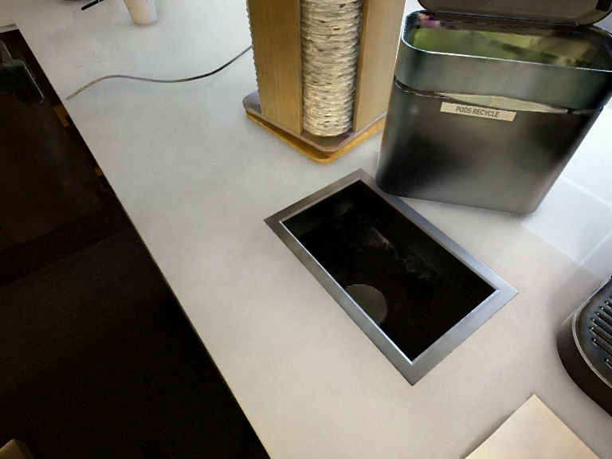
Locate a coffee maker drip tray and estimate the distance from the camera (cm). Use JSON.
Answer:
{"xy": [597, 382], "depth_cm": 37.0}

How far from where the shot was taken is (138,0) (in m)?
0.926

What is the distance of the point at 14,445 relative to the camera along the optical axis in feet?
1.585

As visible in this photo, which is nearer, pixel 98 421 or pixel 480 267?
pixel 480 267

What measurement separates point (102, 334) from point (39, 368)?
0.209 m

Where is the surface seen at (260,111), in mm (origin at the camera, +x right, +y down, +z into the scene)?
(-80, -206, 668)

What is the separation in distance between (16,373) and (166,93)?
3.725 ft

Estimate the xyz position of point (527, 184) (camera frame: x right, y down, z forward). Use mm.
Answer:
(294, -60, 504)

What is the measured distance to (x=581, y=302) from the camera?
0.459 m

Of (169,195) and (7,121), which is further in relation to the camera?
(7,121)

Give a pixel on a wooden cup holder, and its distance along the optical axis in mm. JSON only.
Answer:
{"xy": [374, 60], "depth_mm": 554}

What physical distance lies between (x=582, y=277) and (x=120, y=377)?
4.294 feet

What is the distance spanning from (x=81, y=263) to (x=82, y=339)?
35.2cm

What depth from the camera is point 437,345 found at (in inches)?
16.69

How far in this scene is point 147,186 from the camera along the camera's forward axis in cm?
59.3

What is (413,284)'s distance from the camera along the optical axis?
2.088 feet

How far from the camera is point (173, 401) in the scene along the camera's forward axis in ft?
3.970

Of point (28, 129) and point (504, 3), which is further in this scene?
point (28, 129)

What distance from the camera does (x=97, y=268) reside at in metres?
1.540
